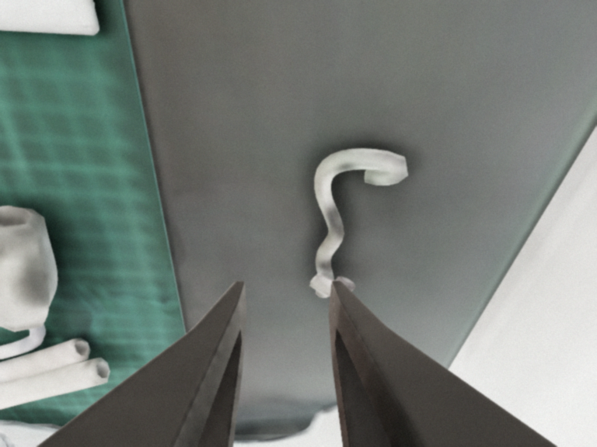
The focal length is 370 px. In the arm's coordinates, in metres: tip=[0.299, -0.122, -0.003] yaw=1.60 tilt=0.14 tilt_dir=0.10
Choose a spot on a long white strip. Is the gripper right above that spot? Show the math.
Long white strip: pixel (47, 365)
Going straight down, the gripper lands at: (286, 226)
Gap right in the image ≈ -0.111 m
Gap up in the image ≈ -0.074 m
Image right, in the arm's axes = (cos(yaw), sin(yaw)) = (cos(1.60), sin(1.60)) = (-0.029, 1.000)
Image up, in the arm's axes = (-sin(yaw), cos(yaw)) = (-1.000, -0.029)
Move = gap right × image right + gap up × image up = -0.111 × (-0.029, 1.000) + (-0.074) × (-1.000, -0.029) = (0.077, -0.109) m
Target = tip + move = (0.299, -0.122) + (0.077, -0.109) = (0.376, -0.231) m
Length of the move = √(0.077² + (-0.109)²) = 0.133 m
Lined up (within 0.02 m)? 0.133 ≥ 0.02, so no
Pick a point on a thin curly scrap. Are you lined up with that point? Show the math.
Thin curly scrap: pixel (380, 171)
Going straight down, the gripper lands at: (286, 226)
Gap right in the image ≈ 0.031 m
Gap up in the image ≈ 0.030 m
Image right, in the arm's axes = (cos(yaw), sin(yaw)) = (cos(1.60), sin(1.60)) = (-0.029, 1.000)
Image up, in the arm's axes = (-sin(yaw), cos(yaw)) = (-1.000, -0.029)
Move = gap right × image right + gap up × image up = 0.031 × (-0.029, 1.000) + 0.030 × (-1.000, -0.029) = (-0.031, 0.030) m
Target = tip + move = (0.299, -0.122) + (-0.031, 0.030) = (0.268, -0.092) m
Length of the move = √((-0.031)² + 0.030²) = 0.043 m
Lined up (within 0.02 m)? 0.043 ≥ 0.02, so no
